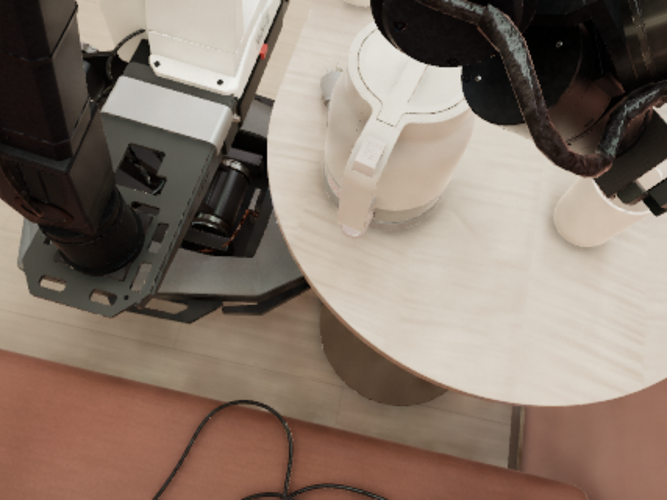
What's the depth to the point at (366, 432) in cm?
About 122.0 cm
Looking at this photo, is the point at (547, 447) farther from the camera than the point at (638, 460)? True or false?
True
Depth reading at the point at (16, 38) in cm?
About 25.3 cm
